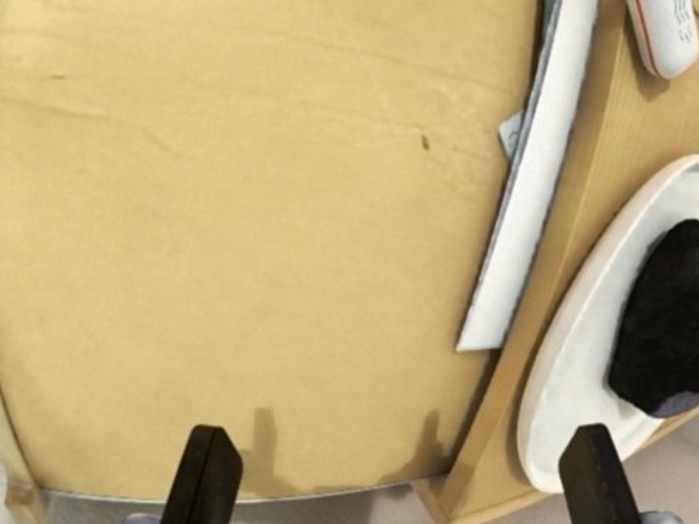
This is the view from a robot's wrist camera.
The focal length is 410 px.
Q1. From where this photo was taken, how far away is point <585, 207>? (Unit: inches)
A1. Roughly 7 inches

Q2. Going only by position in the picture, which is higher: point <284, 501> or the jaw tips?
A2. The jaw tips

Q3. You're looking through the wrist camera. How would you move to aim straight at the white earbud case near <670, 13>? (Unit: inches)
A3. Right 5 inches, then up 4 inches

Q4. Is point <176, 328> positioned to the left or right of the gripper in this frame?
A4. Left

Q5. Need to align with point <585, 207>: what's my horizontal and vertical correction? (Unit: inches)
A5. Right 3 inches, then up 1 inch

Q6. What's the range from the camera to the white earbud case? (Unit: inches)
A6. Roughly 5 inches

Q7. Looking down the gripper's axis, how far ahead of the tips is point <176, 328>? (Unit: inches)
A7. Roughly 2 inches

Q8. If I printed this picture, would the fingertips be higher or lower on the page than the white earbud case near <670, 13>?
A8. Lower

